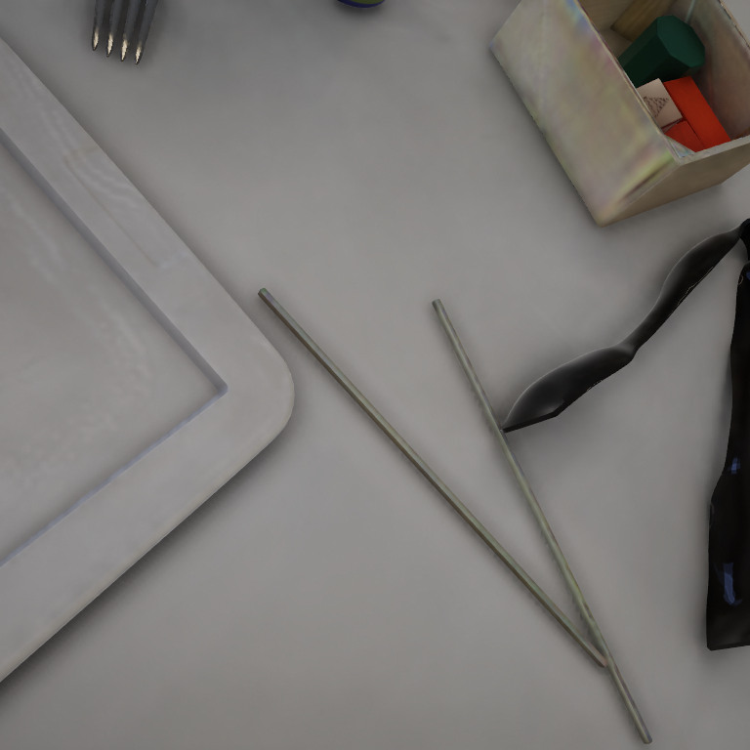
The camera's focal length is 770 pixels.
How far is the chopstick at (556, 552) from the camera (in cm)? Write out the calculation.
Actual span ~ 21.9 cm
Endpoints: (434, 299), (649, 743)
Apparent span = sqrt((649 - 434)**2 + (743 - 299)**2) = 493 px
Depth = focal length * actual span / apparent span = 770 * 21.9 / 493 = 34.2 cm
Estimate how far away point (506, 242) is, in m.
0.41
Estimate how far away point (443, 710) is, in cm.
30.4
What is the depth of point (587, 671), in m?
0.34
